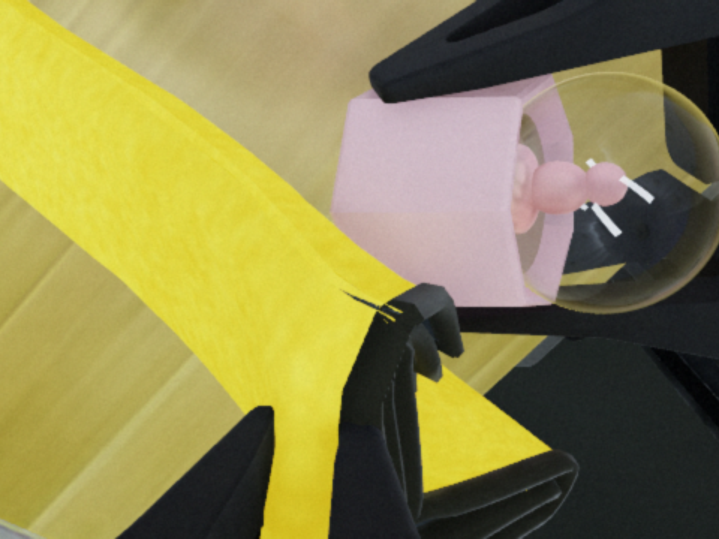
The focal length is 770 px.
### How far away from the viewer does the yellow cloth at pixel (324, 363) sit?
A: 19 centimeters B: 5 centimeters C: 2 centimeters D: 9 centimeters
D: 9 centimeters

### Quick one: how much further out is pixel (499, 234) than pixel (307, 388)?
A: 3 centimeters B: 6 centimeters
A: 3 centimeters

### Depth to pixel (393, 499), please.
A: 7 centimeters B: 12 centimeters
A: 7 centimeters

### I'd like the distance from the camera to pixel (474, 318).
A: 16 centimeters B: 9 centimeters
A: 16 centimeters

### Would you say pixel (53, 77) or pixel (375, 192) is farther from the camera?
A: pixel (375, 192) B: pixel (53, 77)
B: pixel (53, 77)

### Work out how far pixel (375, 159) is from the yellow cloth at pixel (324, 363).
A: 5 centimeters B: 3 centimeters C: 8 centimeters D: 14 centimeters
A: 5 centimeters

### distance from camera to pixel (375, 159)?
A: 14 centimeters B: 7 centimeters
A: 14 centimeters

